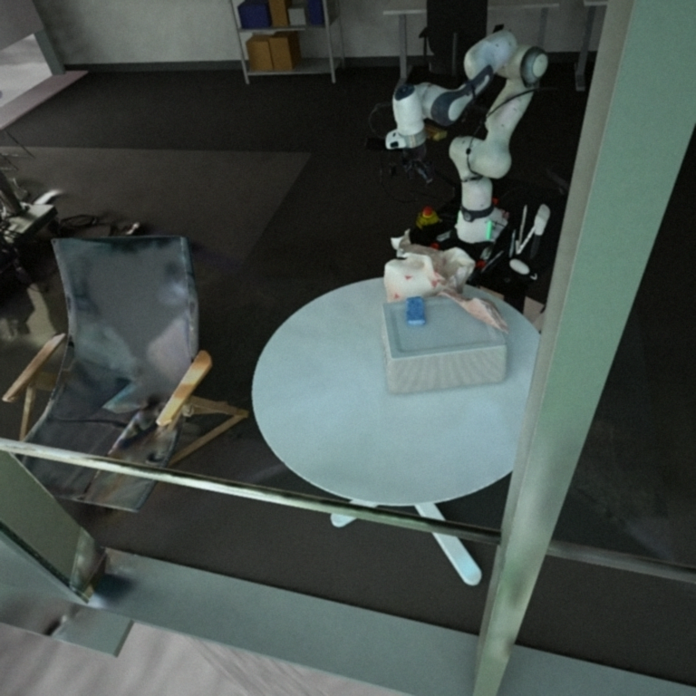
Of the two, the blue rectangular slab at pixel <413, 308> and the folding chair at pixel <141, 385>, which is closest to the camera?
blue rectangular slab
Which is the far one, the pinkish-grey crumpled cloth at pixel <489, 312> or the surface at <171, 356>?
surface at <171, 356>
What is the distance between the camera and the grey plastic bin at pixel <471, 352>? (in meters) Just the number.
1.66
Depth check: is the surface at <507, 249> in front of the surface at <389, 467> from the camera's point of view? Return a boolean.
false
